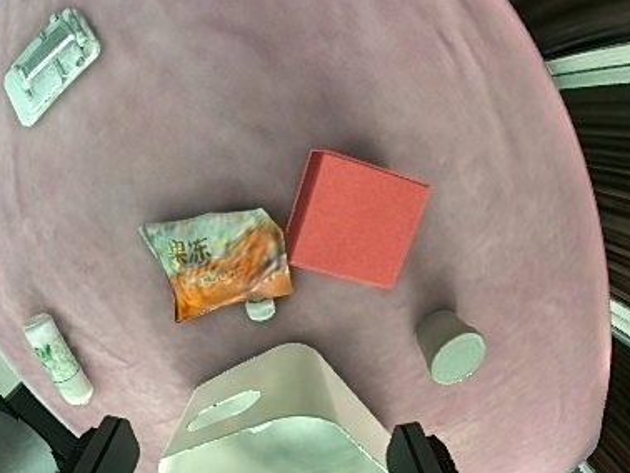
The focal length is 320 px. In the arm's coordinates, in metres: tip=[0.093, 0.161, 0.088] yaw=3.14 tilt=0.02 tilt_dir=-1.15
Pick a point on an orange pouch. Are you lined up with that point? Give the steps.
Orange pouch: at (244, 248)
Going straight down, the gripper lands at: (272, 268)
Gap right in the picture: about -0.020 m
Gap up in the picture: about 0.019 m
Picture right, in the arm's axes = (cos(yaw), sin(yaw)) = (cos(3.14), sin(3.14)) = (-1.000, 0.002)
Picture up, in the arm's axes = (-sin(yaw), cos(yaw)) = (-0.002, -1.000)
Move = gap right * picture right + gap up * picture up = -0.020 * (-1.000, 0.002) + 0.019 * (-0.002, -1.000) = (0.020, -0.019) m
New position = tip + move = (0.093, 0.161) + (0.020, -0.019) = (0.113, 0.142) m
Length of the move = sqrt(0.020^2 + (-0.019)^2) = 0.028 m
Lined up (within 0.02 m)? 0.028 >= 0.02, so no
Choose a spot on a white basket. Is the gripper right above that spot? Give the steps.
White basket: at (229, 447)
Going straight down, the gripper lands at: (272, 268)
Gap right in the picture: about -0.049 m
Gap up in the picture: about -0.214 m
Picture right, in the arm's axes = (cos(yaw), sin(yaw)) = (cos(3.14), sin(3.14)) = (-1.000, 0.002)
Picture up, in the arm's axes = (-sin(yaw), cos(yaw)) = (-0.002, -1.000)
Move = gap right * picture right + gap up * picture up = -0.049 * (-1.000, 0.002) + (-0.214) * (-0.002, -1.000) = (0.049, 0.214) m
New position = tip + move = (0.093, 0.161) + (0.049, 0.214) = (0.142, 0.375) m
Length of the move = sqrt(0.049^2 + 0.214^2) = 0.220 m
Lined up (within 0.02 m)? 0.220 >= 0.02, so no
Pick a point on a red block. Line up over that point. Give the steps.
Red block: at (372, 247)
Going straight down, the gripper lands at: (272, 268)
Gap right in the picture: about 0.061 m
Gap up in the picture: about 0.033 m
Picture right, in the arm's axes = (cos(yaw), sin(yaw)) = (cos(3.14), sin(3.14)) = (-1.000, 0.002)
Picture up, in the arm's axes = (-sin(yaw), cos(yaw)) = (-0.002, -1.000)
Move = gap right * picture right + gap up * picture up = 0.061 * (-1.000, 0.002) + 0.033 * (-0.002, -1.000) = (-0.061, -0.033) m
New position = tip + move = (0.093, 0.161) + (-0.061, -0.033) = (0.032, 0.128) m
Length of the move = sqrt((-0.061)^2 + (-0.033)^2) = 0.069 m
Lined up to begin with (within 0.02 m)? 0.069 >= 0.02, so no
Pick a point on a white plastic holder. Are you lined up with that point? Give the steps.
White plastic holder: at (62, 54)
Going straight down, the gripper lands at: (272, 268)
Gap right in the picture: about -0.185 m
Gap up in the picture: about 0.185 m
Picture right, in the arm's axes = (cos(yaw), sin(yaw)) = (cos(3.14), sin(3.14)) = (-1.000, 0.002)
Picture up, in the arm's axes = (-sin(yaw), cos(yaw)) = (-0.002, -1.000)
Move = gap right * picture right + gap up * picture up = -0.185 * (-1.000, 0.002) + 0.185 * (-0.002, -1.000) = (0.185, -0.185) m
New position = tip + move = (0.093, 0.161) + (0.185, -0.185) = (0.278, -0.024) m
Length of the move = sqrt(0.185^2 + (-0.185)^2) = 0.262 m
Lined up (within 0.02 m)? 0.262 >= 0.02, so no
